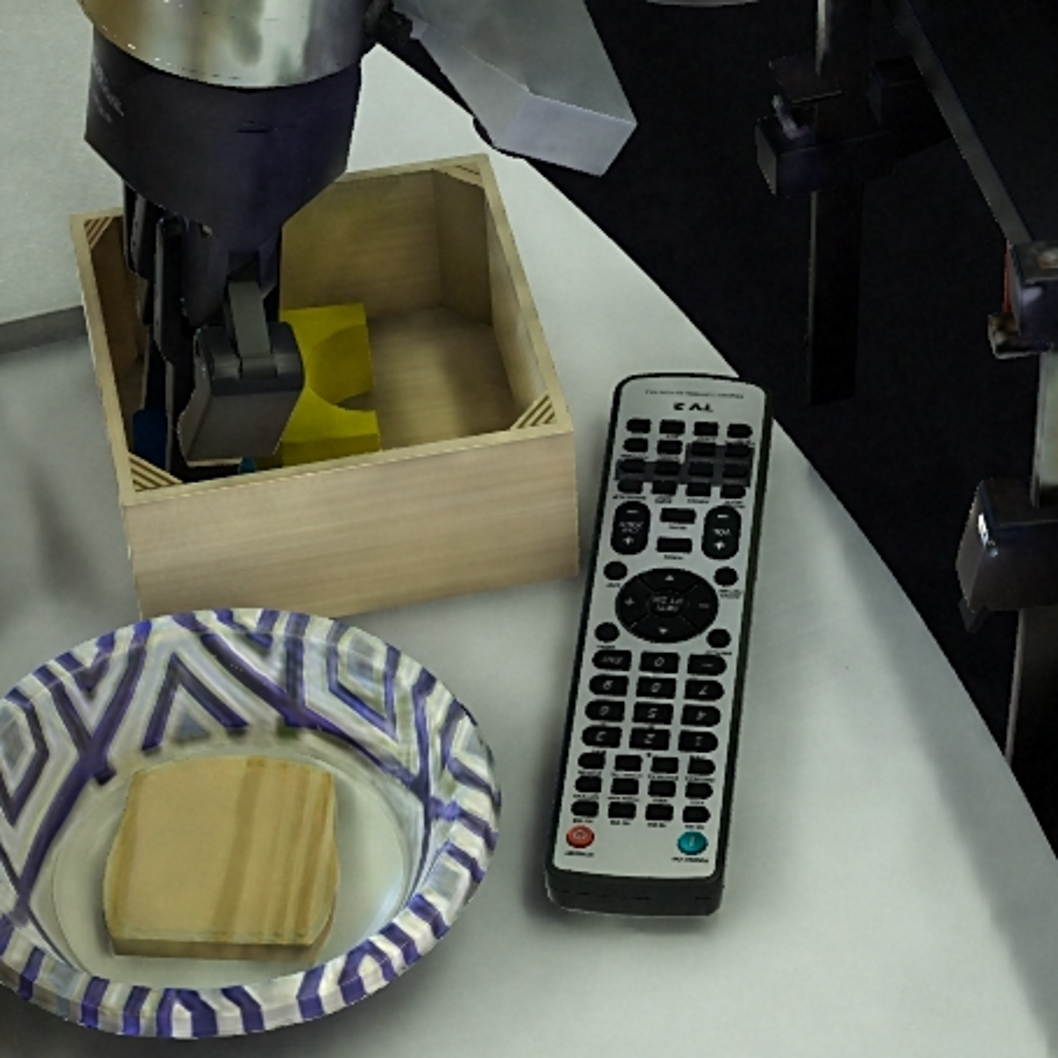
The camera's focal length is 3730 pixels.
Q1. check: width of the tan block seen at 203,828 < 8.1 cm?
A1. yep

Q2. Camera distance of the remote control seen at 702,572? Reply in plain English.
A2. The remote control seen at 702,572 sits about 110.7 cm away.

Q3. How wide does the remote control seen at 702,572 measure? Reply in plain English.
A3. I'd say 5.0 cm.

